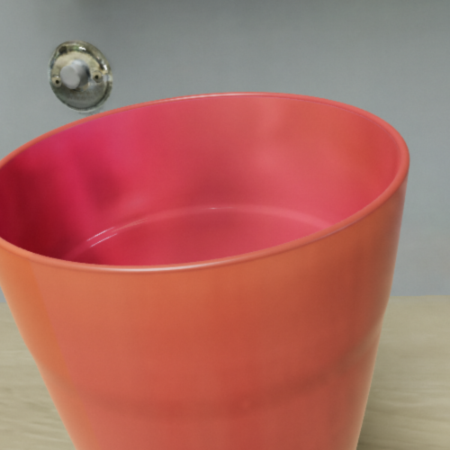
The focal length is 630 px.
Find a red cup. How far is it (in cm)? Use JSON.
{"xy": [170, 353], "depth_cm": 9.6}
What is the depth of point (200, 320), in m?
0.092
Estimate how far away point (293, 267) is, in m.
0.090
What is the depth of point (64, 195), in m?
0.149
